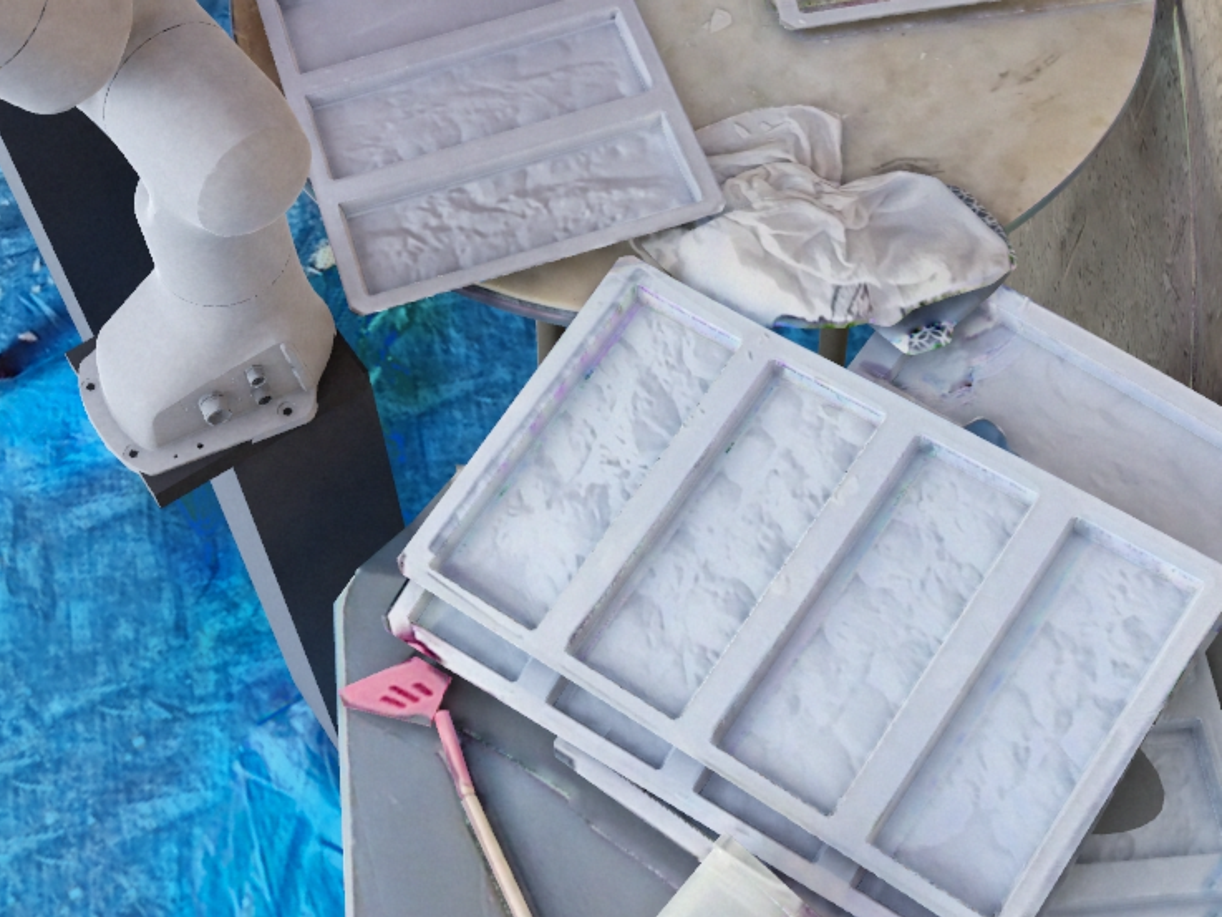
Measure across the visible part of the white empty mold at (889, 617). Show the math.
True size ≈ 54.4 cm
Endpoints: (525, 386), (1125, 768)
Apparent size = √((1125 − 525)² + (768 − 386)²) = 711 px
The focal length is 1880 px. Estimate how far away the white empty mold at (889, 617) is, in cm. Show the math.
Distance = focal length × true size ÷ apparent size = 1880 × 54.4 ÷ 711 = 143.8 cm
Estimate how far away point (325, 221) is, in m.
1.651
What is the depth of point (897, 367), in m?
1.557
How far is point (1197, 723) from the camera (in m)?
1.436
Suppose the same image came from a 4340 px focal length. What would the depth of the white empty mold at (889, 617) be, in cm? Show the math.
Distance = focal length × true size ÷ apparent size = 4340 × 54.4 ÷ 711 = 332.1 cm
